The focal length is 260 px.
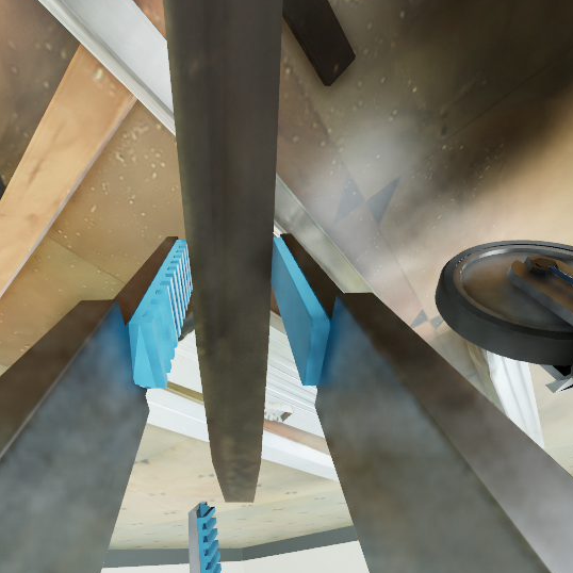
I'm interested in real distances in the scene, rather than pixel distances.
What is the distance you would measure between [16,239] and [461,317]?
495mm

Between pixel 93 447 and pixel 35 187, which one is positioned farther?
pixel 35 187

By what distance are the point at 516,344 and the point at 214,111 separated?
0.359 metres

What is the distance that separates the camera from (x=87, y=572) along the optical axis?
0.024 metres

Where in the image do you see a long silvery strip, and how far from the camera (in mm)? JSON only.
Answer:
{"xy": [102, 20], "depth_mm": 150}

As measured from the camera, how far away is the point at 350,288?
37.8 centimetres

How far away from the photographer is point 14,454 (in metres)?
0.016

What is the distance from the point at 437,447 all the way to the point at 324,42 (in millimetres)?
293

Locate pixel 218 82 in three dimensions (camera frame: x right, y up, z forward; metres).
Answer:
(-0.019, 0.049, 0.063)

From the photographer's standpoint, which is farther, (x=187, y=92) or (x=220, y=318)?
(x=220, y=318)

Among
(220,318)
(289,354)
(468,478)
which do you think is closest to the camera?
(468,478)

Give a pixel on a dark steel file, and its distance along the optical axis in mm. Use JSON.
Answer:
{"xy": [229, 154], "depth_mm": 70}

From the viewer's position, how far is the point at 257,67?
63 mm

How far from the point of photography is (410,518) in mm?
26

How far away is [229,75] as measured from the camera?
6.2 cm

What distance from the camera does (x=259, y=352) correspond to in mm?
104

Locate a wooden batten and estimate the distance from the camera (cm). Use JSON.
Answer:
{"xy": [54, 165], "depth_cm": 19.3}

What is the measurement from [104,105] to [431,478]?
27.7 centimetres

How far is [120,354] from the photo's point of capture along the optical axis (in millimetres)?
35

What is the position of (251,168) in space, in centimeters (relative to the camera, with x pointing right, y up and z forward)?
(-1.2, 3.2, 7.2)
